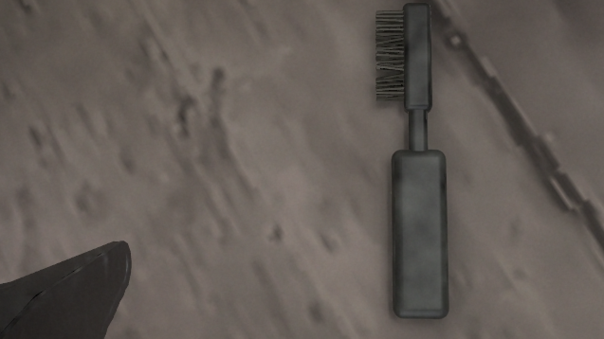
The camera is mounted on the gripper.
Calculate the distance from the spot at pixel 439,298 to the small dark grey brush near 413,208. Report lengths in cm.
2.8 centimeters
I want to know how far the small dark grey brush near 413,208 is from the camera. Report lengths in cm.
21.6 centimeters
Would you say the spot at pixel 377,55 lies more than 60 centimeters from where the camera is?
no
